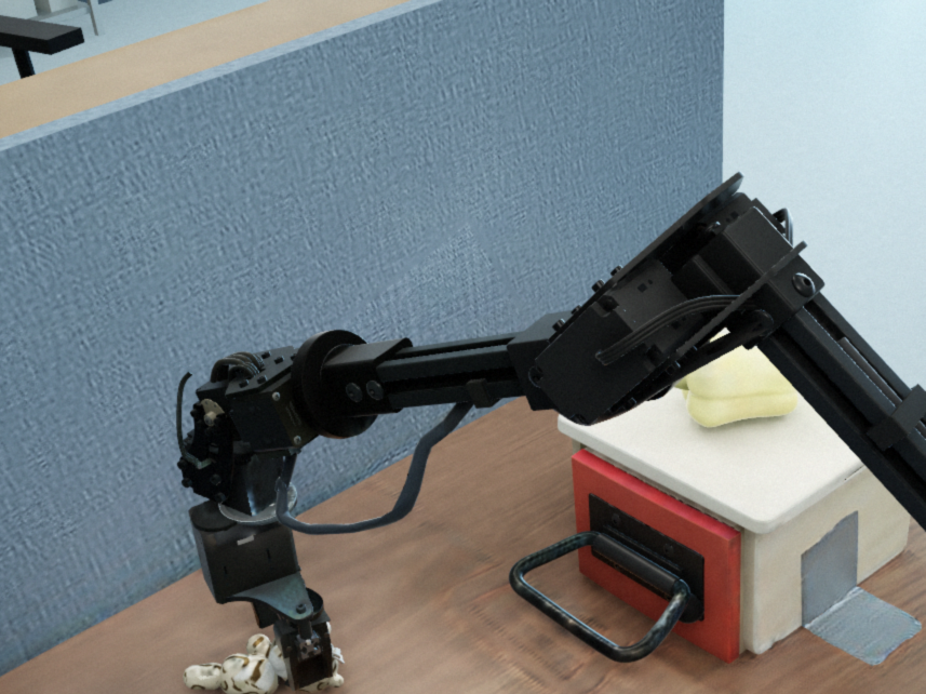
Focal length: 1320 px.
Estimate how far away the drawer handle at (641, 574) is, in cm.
73.0
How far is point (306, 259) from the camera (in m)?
0.82
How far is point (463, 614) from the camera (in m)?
0.78
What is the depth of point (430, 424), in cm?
94.5
